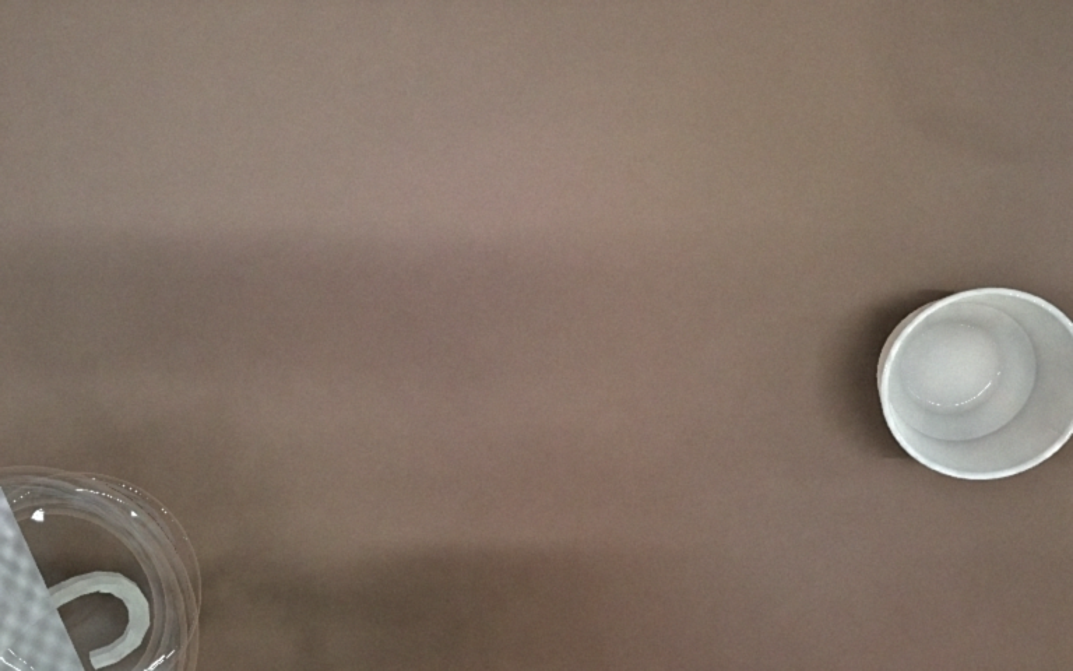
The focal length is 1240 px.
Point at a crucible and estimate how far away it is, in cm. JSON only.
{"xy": [939, 392], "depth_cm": 29.5}
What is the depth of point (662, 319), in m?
0.298
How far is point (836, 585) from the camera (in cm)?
30.4
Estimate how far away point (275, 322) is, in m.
0.301
